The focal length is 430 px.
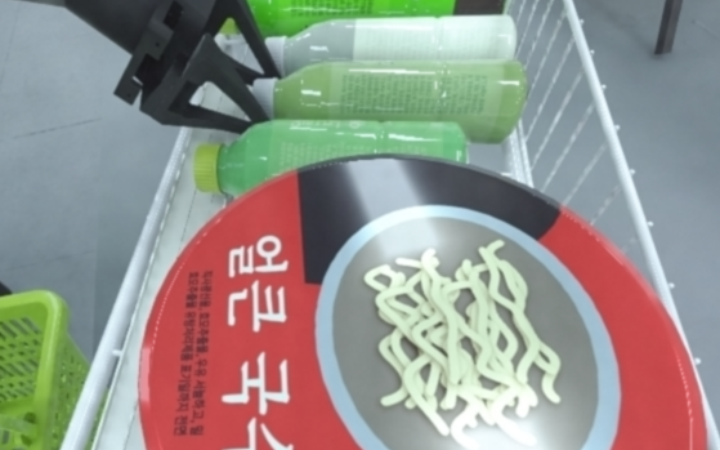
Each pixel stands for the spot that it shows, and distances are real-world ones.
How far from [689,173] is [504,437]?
956 mm

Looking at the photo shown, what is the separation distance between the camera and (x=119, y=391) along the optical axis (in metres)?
0.203

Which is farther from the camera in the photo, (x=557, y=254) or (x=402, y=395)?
(x=557, y=254)

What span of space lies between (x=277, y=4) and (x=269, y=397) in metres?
0.351

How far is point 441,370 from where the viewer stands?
0.102 meters

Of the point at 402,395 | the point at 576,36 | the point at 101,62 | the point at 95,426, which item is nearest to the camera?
the point at 402,395

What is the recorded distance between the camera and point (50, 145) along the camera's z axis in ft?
2.888

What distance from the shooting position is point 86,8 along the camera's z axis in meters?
0.251

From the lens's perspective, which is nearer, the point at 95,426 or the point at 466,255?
the point at 466,255

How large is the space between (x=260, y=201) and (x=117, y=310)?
173mm

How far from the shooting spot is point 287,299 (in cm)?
11.1

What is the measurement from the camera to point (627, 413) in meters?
0.101

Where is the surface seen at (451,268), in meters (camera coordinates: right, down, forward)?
(0.022, 0.013, 0.121)

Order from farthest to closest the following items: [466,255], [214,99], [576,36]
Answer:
1. [214,99]
2. [576,36]
3. [466,255]

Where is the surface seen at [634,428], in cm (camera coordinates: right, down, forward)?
(5.6, 4.4, 9.9)

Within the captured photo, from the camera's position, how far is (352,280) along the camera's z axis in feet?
0.381

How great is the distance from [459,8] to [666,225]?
62.5 cm

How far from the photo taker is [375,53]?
344mm

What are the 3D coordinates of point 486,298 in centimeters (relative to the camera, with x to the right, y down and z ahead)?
(3.0, 2.0, 11.6)

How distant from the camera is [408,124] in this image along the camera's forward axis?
0.269 metres

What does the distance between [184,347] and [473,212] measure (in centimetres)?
8.9

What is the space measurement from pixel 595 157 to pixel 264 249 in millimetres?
176

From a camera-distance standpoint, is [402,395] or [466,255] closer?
[402,395]
